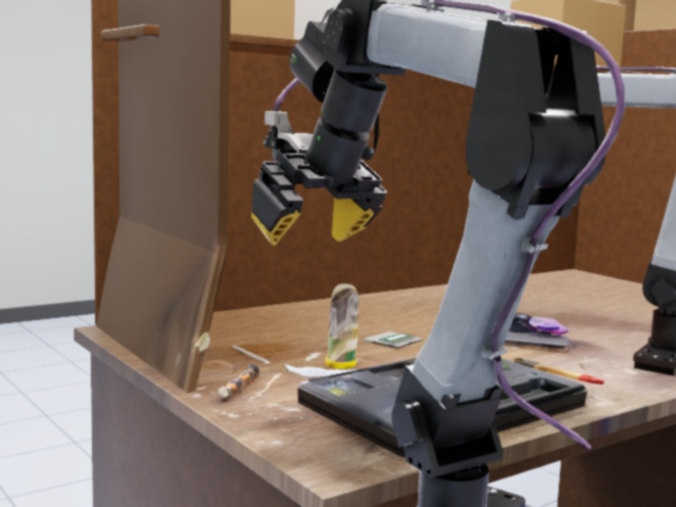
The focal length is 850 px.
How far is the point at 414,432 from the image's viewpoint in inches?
28.97

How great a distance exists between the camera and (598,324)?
1661mm

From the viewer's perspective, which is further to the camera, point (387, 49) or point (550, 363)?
point (550, 363)

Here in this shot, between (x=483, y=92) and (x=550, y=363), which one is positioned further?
(x=550, y=363)

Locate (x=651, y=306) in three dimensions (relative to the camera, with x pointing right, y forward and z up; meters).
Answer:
(0.688, 1.841, -0.117)

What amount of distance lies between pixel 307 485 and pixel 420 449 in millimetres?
210

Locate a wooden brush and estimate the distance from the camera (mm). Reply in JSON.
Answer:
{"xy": [544, 368], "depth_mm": 1339}

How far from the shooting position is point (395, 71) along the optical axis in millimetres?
852

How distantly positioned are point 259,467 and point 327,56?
474 millimetres

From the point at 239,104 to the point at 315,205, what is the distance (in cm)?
27.0

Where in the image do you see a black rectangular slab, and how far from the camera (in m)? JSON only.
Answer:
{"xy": [557, 343], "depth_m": 1.457}

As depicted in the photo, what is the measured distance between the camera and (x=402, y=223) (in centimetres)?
189.8

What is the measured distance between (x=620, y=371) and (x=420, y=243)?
2.216ft

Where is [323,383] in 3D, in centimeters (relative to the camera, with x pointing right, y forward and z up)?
(-1.9, 115.8, -17.9)

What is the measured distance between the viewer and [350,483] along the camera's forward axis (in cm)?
91.3

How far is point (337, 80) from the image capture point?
33.25 inches

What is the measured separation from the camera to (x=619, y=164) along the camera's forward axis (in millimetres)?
2126

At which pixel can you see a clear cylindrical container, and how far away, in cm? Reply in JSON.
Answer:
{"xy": [338, 353], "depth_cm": 131.9}

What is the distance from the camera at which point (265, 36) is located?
4.647 feet

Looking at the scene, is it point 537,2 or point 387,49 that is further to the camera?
point 537,2
